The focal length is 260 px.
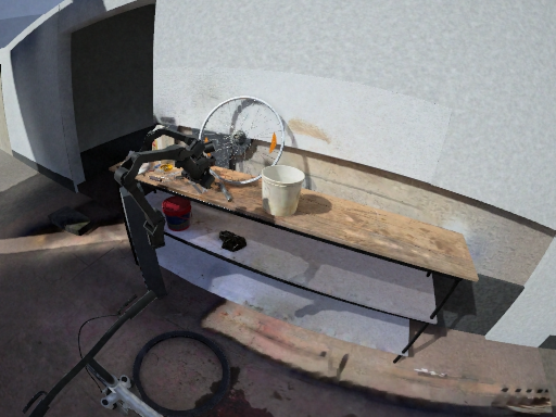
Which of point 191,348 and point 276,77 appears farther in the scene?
point 191,348

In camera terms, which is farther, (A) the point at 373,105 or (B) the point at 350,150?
(B) the point at 350,150

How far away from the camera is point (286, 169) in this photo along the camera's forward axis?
1.45 metres

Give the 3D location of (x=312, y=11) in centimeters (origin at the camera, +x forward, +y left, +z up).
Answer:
(120.4, -19.6, 112.9)

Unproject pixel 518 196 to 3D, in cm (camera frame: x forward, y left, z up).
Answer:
(117.0, -152.2, 7.9)

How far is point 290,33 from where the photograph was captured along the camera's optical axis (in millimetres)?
1312

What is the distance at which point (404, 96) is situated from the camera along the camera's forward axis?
4.108 ft

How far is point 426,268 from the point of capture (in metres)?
1.13

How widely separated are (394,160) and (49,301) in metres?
2.89

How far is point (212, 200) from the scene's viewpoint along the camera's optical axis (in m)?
1.44

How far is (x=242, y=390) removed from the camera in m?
1.36

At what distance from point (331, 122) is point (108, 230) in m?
2.59

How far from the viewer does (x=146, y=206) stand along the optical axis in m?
0.94

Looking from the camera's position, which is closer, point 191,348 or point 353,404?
point 353,404

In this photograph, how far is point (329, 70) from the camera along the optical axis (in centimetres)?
134.4

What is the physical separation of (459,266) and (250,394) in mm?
1420

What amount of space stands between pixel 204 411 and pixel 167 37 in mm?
2544
